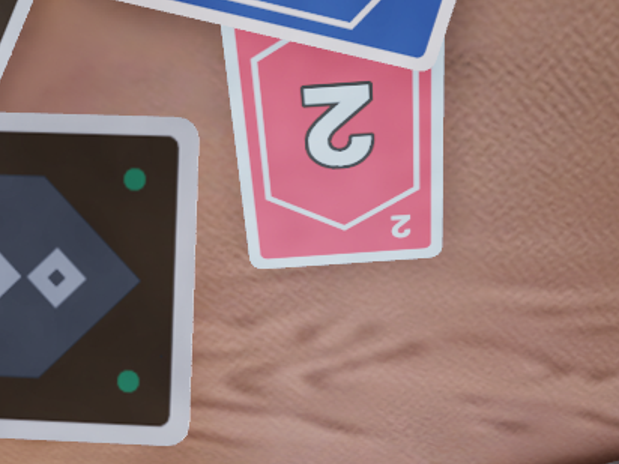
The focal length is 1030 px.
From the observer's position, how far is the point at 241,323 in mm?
302

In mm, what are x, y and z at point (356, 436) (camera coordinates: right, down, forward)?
(15, 66, 327)

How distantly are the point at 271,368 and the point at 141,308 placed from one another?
146mm

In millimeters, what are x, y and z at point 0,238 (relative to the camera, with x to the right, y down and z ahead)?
(-51, 1, 172)

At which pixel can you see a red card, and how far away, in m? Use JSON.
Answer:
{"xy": [373, 188], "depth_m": 0.277}

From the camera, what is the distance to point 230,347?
30.7 cm

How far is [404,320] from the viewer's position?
0.303 m

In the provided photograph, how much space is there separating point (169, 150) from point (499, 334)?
0.164m

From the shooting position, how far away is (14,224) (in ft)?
0.564

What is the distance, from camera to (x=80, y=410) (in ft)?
0.554

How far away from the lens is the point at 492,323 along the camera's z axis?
304 millimetres

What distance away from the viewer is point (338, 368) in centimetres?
31.2

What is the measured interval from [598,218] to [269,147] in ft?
0.307

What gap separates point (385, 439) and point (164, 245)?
17.8 centimetres

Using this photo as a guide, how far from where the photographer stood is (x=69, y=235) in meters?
0.171
